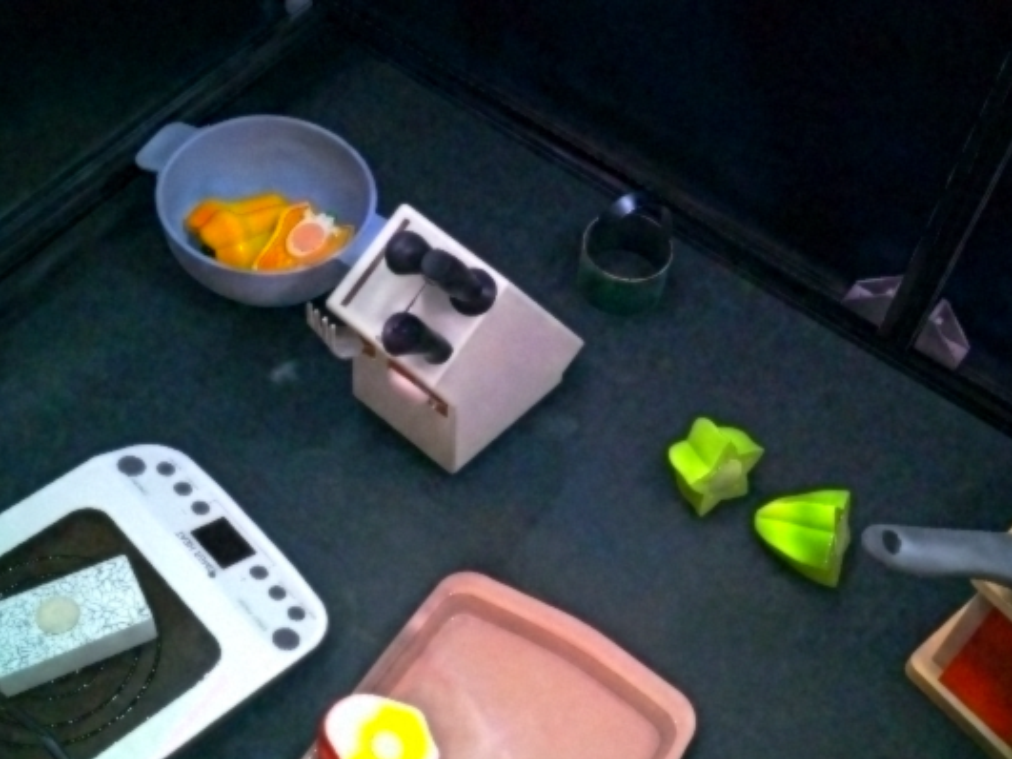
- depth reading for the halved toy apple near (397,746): 67 centimeters
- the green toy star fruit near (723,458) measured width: 5 centimeters
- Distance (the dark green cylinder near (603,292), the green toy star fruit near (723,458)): 14 centimeters
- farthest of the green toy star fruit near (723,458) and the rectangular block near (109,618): the green toy star fruit
